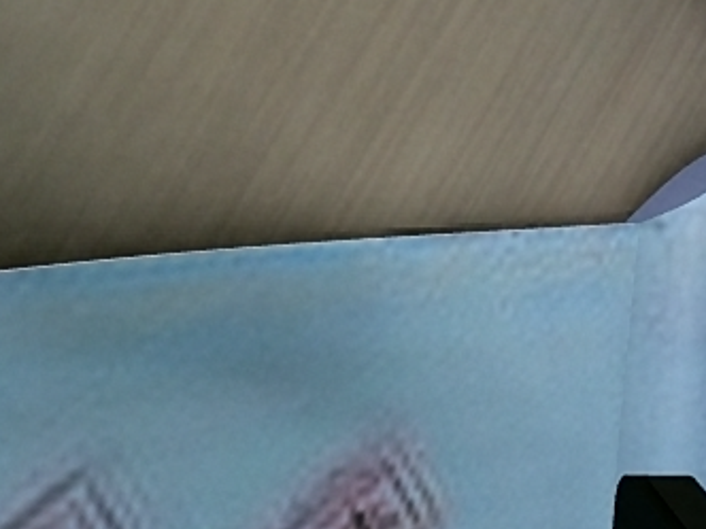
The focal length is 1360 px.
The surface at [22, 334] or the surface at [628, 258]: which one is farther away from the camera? The surface at [628, 258].
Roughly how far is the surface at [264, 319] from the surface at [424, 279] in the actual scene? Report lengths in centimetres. 2.7 cm.
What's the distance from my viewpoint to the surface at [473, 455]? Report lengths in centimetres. 21.2 cm.
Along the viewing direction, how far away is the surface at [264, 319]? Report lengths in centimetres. 18.3 cm.
